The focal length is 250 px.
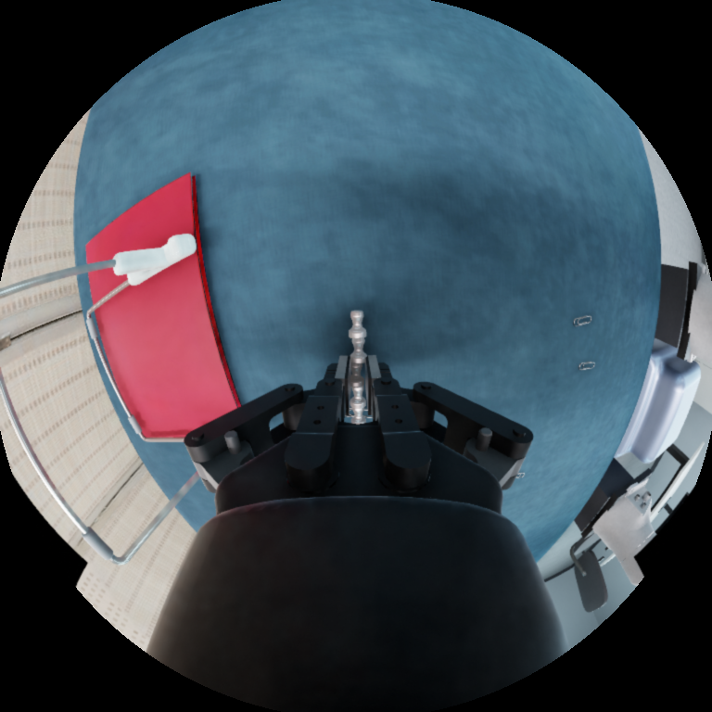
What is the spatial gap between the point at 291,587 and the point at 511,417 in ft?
0.769

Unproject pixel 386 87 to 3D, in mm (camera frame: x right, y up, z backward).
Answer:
(22, 193, -104)

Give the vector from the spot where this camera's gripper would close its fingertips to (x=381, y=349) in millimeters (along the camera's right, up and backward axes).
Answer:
(16, 16, -18)

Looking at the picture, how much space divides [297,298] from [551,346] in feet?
0.689

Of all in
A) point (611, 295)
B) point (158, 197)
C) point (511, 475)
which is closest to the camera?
point (511, 475)

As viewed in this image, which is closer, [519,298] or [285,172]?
[285,172]

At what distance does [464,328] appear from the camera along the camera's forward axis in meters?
0.167

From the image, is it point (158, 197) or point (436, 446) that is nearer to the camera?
point (436, 446)

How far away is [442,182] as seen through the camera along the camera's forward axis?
13.2 cm

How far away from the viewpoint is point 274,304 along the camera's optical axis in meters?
0.163

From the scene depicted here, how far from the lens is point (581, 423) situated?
201 mm

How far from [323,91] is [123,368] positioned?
0.296 m

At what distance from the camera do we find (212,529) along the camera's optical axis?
27 millimetres

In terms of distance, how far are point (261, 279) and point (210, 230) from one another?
0.187ft

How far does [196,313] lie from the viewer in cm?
15.5

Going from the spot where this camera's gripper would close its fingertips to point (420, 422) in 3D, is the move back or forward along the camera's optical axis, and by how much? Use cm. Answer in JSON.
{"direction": "back", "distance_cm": 4.5}

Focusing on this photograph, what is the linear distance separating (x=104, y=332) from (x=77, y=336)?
0.228 m

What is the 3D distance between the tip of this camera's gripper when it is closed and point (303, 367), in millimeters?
46

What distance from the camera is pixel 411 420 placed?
78mm

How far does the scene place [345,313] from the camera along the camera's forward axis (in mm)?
165

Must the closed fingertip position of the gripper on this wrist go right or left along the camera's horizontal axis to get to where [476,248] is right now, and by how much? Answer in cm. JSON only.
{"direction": "right", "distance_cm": 8.2}

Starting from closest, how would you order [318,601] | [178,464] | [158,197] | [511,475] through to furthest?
[318,601] → [511,475] → [158,197] → [178,464]

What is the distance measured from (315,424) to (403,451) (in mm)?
32

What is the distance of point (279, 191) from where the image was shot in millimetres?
136

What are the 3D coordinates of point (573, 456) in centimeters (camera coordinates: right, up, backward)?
(28.3, -13.1, -22.0)

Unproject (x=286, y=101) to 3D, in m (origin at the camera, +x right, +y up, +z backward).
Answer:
(-0.050, 0.183, -0.108)
